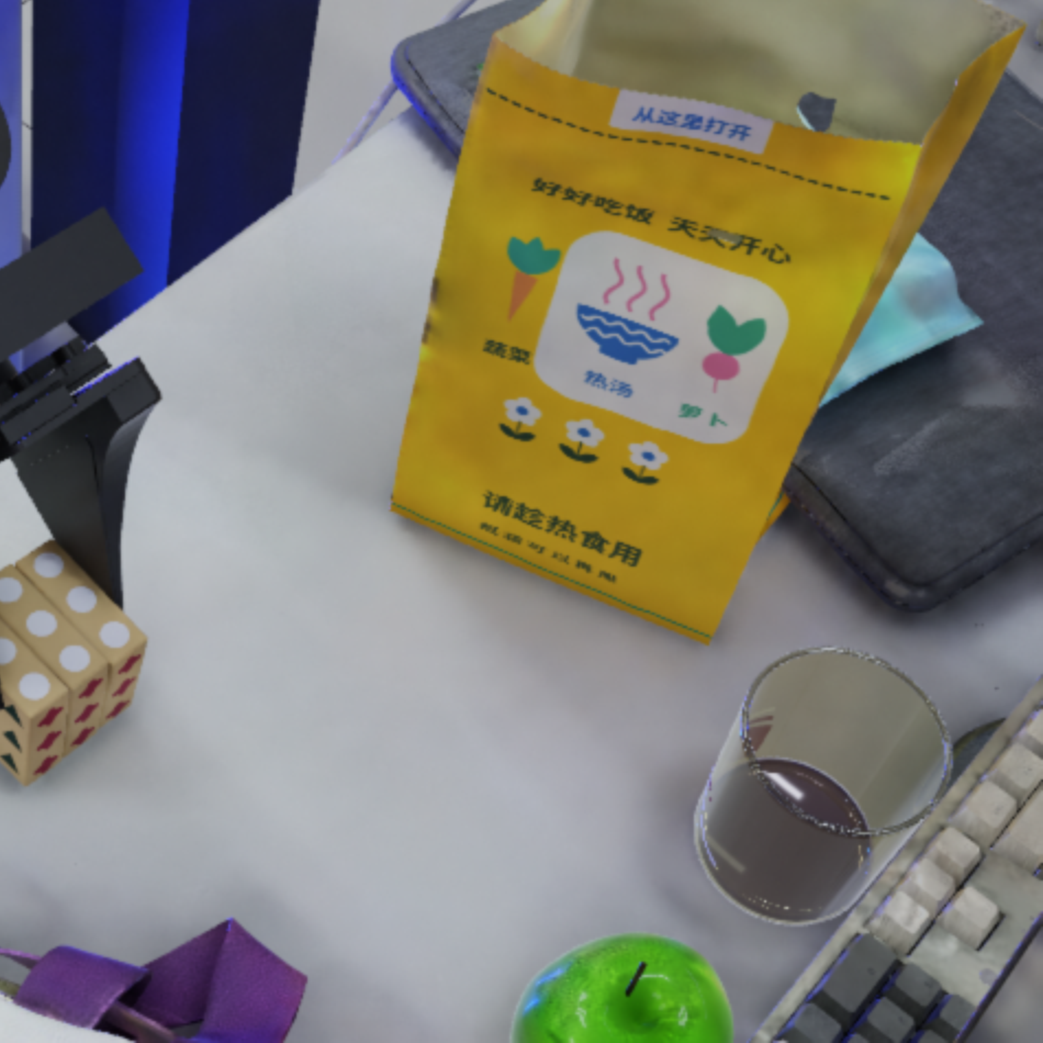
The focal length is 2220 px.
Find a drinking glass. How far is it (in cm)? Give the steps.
Position in the image: (787, 774)
Edges: (758, 917), (886, 661)
Span in the image = √((886 − 758)² + (917 − 661)²) = 286 px
Real span ≈ 11.2 cm
Depth = focal length × real span / span in the image = 2220 × 11.2 / 286 = 86.9 cm
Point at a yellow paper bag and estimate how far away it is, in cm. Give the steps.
Position in the image: (708, 282)
Edges: (463, 144), (856, 340)
Span in the image = √((856 − 463)² + (340 − 144)²) = 439 px
Real span ≈ 15.8 cm
Depth = focal length × real span / span in the image = 2220 × 15.8 / 439 = 79.9 cm
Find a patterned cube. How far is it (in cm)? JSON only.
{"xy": [91, 657], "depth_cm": 83.1}
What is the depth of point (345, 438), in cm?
98.2
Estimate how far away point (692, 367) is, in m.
0.828
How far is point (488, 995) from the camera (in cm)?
84.0
